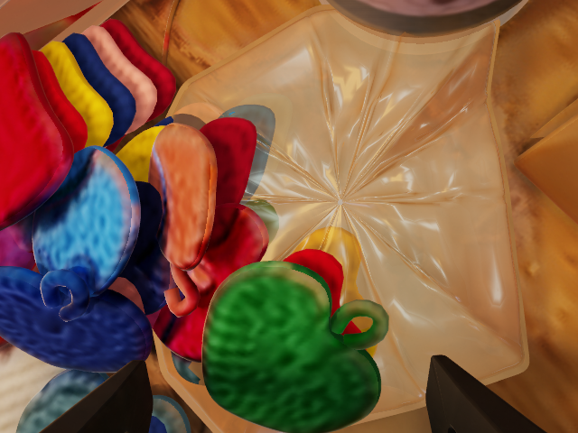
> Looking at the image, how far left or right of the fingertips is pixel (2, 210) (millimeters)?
Left by 61 mm
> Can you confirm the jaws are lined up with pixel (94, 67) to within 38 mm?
No
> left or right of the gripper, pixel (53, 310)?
Left
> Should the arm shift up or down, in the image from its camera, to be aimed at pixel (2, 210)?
Up
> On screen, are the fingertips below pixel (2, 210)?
Yes
